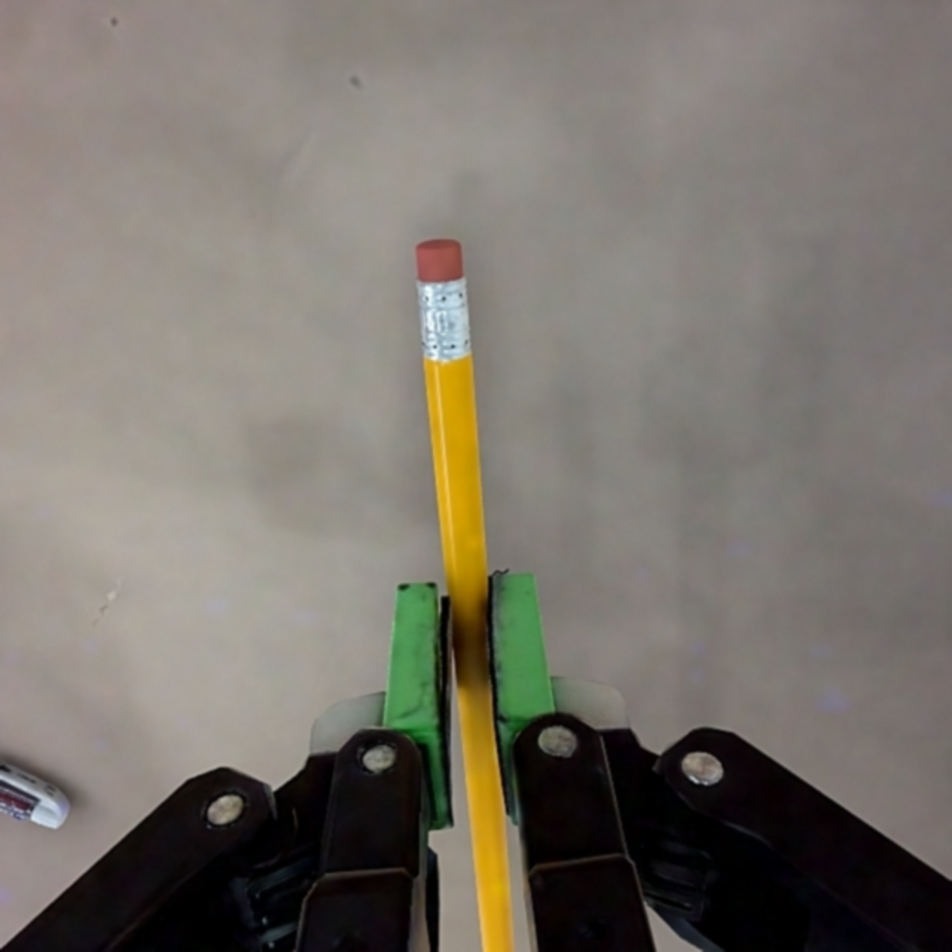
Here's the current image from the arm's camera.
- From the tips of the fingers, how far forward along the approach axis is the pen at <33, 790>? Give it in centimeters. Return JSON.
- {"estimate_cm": 6.6}
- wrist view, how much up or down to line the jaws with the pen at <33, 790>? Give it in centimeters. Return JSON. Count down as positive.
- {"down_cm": 11.0}
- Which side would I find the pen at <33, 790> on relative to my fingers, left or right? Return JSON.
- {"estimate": "left"}
